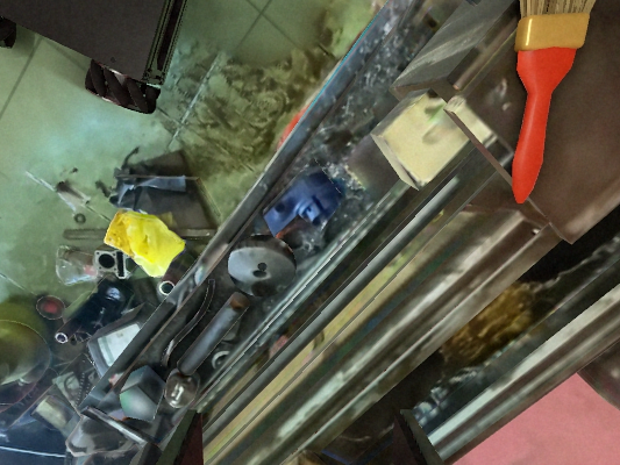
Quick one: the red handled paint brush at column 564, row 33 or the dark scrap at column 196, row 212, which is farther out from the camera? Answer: The dark scrap, by depth.
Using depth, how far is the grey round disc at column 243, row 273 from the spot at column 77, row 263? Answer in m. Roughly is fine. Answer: That's roughly 0.82 meters.
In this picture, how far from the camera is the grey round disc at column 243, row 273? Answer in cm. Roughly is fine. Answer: 51 centimeters, roughly.
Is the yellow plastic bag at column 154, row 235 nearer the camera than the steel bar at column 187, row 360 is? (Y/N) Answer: N
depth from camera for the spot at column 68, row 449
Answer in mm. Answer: Around 1120 millimeters.
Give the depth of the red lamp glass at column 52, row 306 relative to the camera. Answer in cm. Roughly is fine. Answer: That's 106 centimeters.
